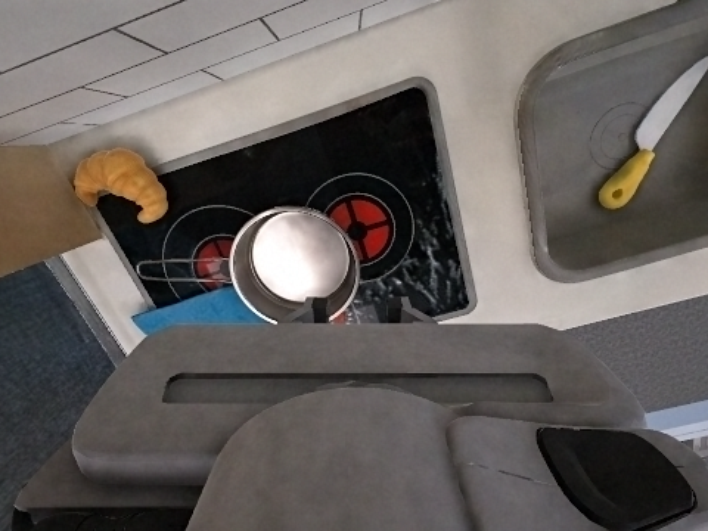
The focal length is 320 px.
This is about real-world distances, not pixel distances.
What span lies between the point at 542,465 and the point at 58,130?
1.030 ft

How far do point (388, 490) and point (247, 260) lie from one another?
0.762ft

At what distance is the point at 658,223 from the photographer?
0.290 metres

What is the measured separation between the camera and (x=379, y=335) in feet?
0.491

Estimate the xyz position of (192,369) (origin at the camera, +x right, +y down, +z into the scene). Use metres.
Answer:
(-0.064, 0.041, 0.129)

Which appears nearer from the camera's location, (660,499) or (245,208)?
(660,499)

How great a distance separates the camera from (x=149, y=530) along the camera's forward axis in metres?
0.087

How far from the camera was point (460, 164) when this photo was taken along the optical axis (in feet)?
0.808

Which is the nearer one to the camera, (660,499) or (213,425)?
(660,499)

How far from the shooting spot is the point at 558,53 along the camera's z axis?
0.216m

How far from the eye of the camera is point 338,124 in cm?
23.3

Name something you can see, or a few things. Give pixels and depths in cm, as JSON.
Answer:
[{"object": "toy knife", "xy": [668, 101], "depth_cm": 28.5}, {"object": "silver metal pot", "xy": [286, 251], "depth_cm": 26.7}, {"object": "golden orange croissant", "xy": [133, 177], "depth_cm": 22.9}]

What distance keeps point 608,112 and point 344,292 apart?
0.288 m

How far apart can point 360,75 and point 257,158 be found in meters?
0.094

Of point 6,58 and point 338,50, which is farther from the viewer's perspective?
point 338,50

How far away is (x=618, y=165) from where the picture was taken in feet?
1.013

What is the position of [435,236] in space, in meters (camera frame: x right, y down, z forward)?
(0.066, -0.023, 0.262)

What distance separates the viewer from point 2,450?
0.319 meters
